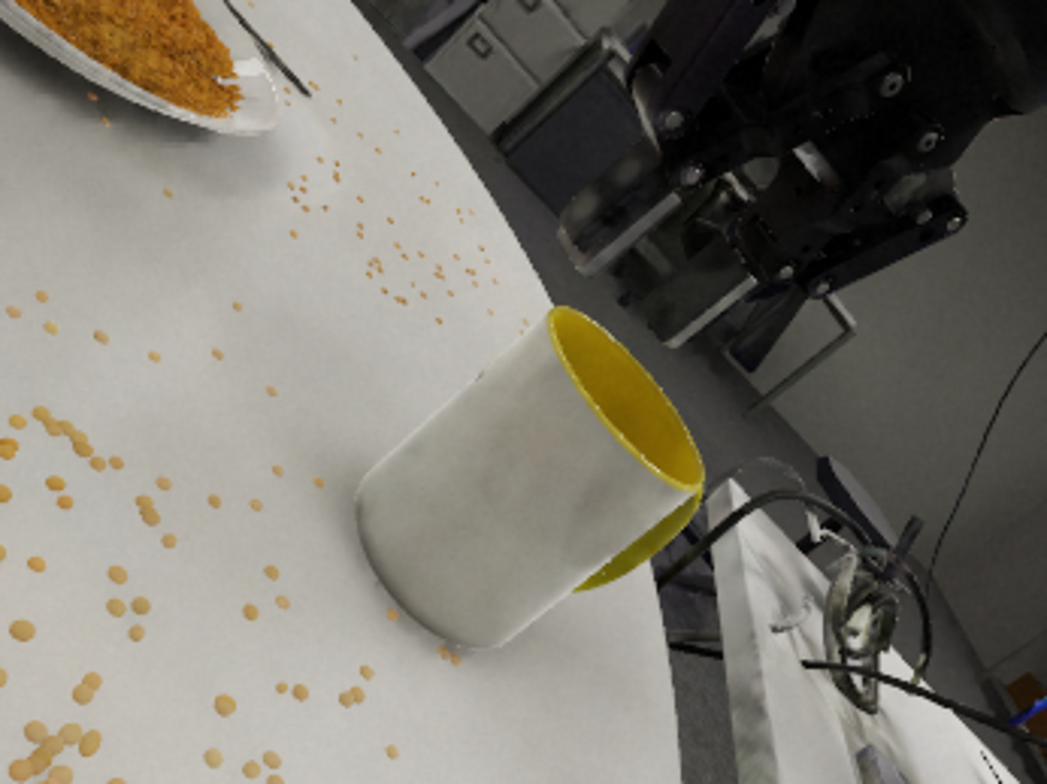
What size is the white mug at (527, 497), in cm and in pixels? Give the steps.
True span ≈ 12.6 cm
Endpoints: (402, 610), (656, 384)
Apparent span = √((656 − 402)² + (610 − 384)²) = 340 px
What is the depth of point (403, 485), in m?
0.31
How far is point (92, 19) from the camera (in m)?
0.38
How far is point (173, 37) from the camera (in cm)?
42.3
